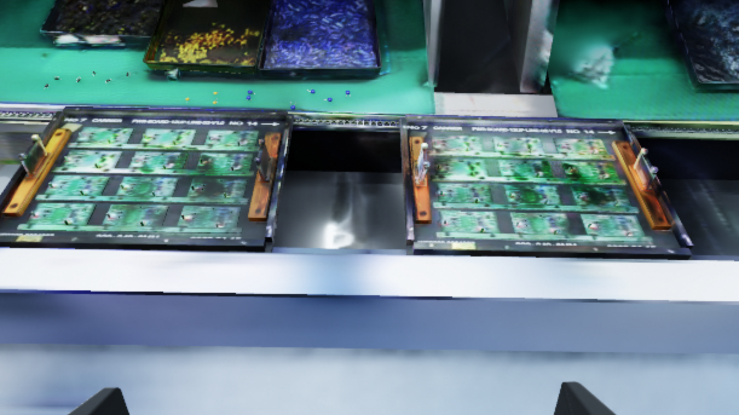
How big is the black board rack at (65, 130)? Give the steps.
Actual span ≈ 32.8 cm
Opposite edges: (13, 176), (283, 181)
Apparent span = √((283 − 13)² + (181 − 176)²) = 270 px
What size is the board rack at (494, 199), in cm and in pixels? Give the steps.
Actual span ≈ 32.5 cm
Opposite edges: (402, 184), (663, 189)
Apparent span = √((663 − 402)² + (189 − 184)²) = 261 px
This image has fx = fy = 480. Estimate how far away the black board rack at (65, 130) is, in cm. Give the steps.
Distance from the camera = focal length × actual span / apparent span = 480 × 32.8 / 270 = 58.3 cm
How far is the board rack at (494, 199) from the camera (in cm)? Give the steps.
Distance from the camera = focal length × actual span / apparent span = 480 × 32.5 / 261 = 59.8 cm
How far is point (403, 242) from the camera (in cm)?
68.5
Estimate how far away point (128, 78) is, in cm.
71.9
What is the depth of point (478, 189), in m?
0.60
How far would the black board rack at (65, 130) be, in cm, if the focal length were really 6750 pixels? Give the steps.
Distance from the camera = focal length × actual span / apparent span = 6750 × 32.8 / 270 = 820.0 cm
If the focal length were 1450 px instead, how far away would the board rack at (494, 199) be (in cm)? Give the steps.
Distance from the camera = focal length × actual span / apparent span = 1450 × 32.5 / 261 = 180.6 cm
